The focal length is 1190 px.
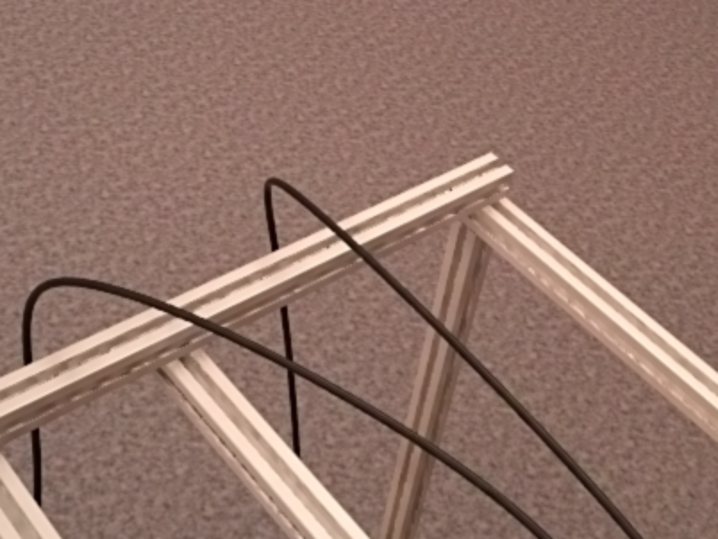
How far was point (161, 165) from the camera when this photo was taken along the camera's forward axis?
1619mm

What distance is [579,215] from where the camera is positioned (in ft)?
5.407

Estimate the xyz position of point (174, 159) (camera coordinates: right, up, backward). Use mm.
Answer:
(-252, 150, -1630)

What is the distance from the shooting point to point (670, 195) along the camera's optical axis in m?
1.703

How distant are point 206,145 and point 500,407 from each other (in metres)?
0.574

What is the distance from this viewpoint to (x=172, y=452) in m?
1.290

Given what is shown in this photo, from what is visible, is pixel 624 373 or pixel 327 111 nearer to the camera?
pixel 624 373

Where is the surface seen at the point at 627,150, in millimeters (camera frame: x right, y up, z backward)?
(403, 178, -1767)

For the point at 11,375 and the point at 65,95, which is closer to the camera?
the point at 11,375

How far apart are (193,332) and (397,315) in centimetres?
91.3

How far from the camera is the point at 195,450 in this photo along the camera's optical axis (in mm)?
1295

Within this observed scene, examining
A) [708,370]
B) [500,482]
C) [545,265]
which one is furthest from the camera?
[500,482]

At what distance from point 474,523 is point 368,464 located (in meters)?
0.131

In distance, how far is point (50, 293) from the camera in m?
1.431

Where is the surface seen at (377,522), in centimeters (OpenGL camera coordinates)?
(2.0, -26.5, -125.7)

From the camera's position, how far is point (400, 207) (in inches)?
25.46

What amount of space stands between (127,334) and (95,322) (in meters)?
0.871

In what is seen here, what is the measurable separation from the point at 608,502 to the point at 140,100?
1350mm

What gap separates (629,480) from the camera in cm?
133.2

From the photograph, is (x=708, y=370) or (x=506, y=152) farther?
(x=506, y=152)

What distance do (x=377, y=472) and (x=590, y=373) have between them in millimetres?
309

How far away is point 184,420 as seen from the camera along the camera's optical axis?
1322 millimetres

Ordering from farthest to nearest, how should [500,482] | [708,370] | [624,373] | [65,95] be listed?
1. [65,95]
2. [624,373]
3. [500,482]
4. [708,370]
